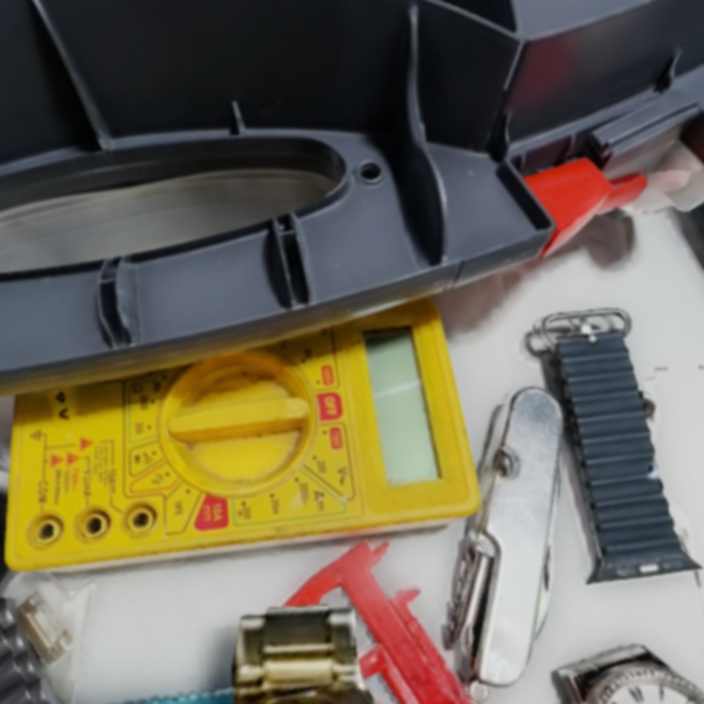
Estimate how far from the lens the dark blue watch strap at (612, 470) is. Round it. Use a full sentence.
The dark blue watch strap at (612, 470) has a depth from the camera of 14 cm.

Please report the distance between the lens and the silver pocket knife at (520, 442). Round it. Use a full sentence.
In this image, the depth of the silver pocket knife at (520, 442) is roughly 13 cm.

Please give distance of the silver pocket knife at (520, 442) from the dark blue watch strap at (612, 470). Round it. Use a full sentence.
The straight-line distance between the silver pocket knife at (520, 442) and the dark blue watch strap at (612, 470) is 3 cm.

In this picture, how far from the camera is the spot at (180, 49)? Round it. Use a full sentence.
The distance from the camera to the spot at (180, 49) is 12 cm.

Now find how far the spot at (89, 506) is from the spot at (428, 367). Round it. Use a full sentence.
A straight line from the spot at (428, 367) to the spot at (89, 506) would be 10 cm long.

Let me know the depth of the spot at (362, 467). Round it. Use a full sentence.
The camera is separated from the spot at (362, 467) by 12 cm.

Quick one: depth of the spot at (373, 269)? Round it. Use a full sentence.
Seen from the camera, the spot at (373, 269) lies at a depth of 12 cm.

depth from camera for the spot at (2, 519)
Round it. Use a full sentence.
The spot at (2, 519) has a depth from the camera of 12 cm.

